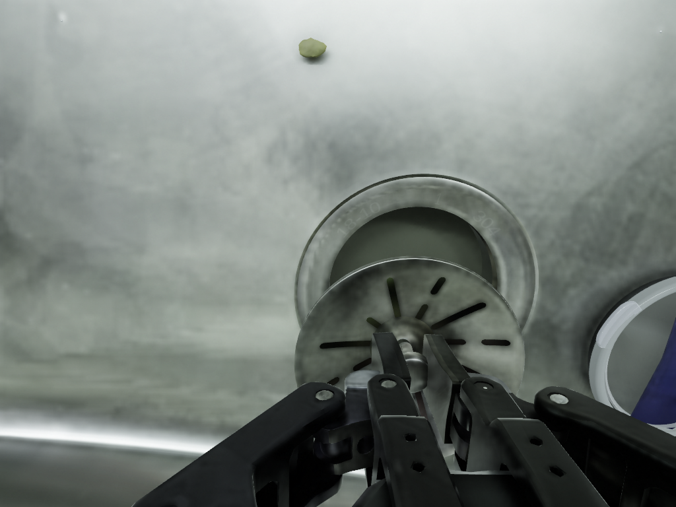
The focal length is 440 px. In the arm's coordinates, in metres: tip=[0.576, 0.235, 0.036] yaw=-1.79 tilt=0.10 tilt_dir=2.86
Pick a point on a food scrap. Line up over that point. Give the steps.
Food scrap: at (313, 51)
Where the gripper would land: (381, 277)
Gap right in the image ≈ -0.038 m
Gap up in the image ≈ 0.111 m
Image right, in the arm's axes = (cos(yaw), sin(yaw)) = (cos(-1.79), sin(-1.79)) = (-0.217, -0.976)
Image up, in the arm's axes = (-sin(yaw), cos(yaw)) = (0.976, -0.217)
Move = gap right × image right + gap up × image up = -0.038 × (-0.217, -0.976) + 0.111 × (0.976, -0.217) = (0.117, 0.013) m
Goal = tip + move = (0.576, 0.235) + (0.117, 0.013) = (0.693, 0.248) m
Distance to move = √(0.117² + 0.013²) = 0.118 m
Lined up before moving (within 0.02 m)? 0.118 ≥ 0.02, so no
